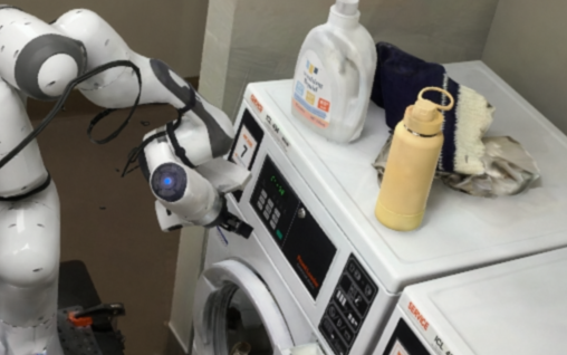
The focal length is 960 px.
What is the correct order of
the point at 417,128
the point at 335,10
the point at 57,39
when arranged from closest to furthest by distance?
the point at 57,39, the point at 417,128, the point at 335,10

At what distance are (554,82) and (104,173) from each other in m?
1.90

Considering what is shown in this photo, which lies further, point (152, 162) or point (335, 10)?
point (335, 10)

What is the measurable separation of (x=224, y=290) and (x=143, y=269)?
1.04 metres

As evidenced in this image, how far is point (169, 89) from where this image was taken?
5.509 feet

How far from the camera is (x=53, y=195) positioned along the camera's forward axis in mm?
1696

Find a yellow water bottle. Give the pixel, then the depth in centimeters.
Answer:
(405,160), 173.9 centimeters

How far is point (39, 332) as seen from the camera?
5.836 feet

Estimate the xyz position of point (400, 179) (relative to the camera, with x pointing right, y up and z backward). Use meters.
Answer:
(0.214, -0.003, -1.764)

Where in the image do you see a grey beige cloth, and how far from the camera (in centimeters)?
(506,152), 202.9 centimeters

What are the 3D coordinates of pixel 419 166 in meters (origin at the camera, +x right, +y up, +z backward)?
(0.246, 0.019, -1.740)

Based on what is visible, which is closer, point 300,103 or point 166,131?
point 166,131

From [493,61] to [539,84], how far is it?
0.19 metres

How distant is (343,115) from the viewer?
2011mm

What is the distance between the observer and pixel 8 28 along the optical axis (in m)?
1.48

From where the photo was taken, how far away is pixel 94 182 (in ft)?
12.01

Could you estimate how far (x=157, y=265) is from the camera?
334.1cm

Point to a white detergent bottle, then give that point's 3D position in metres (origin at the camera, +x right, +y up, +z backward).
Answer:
[328,53], at (0.092, 0.253, -1.954)

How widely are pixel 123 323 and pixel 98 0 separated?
1314mm

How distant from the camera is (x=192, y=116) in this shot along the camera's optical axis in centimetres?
174.1
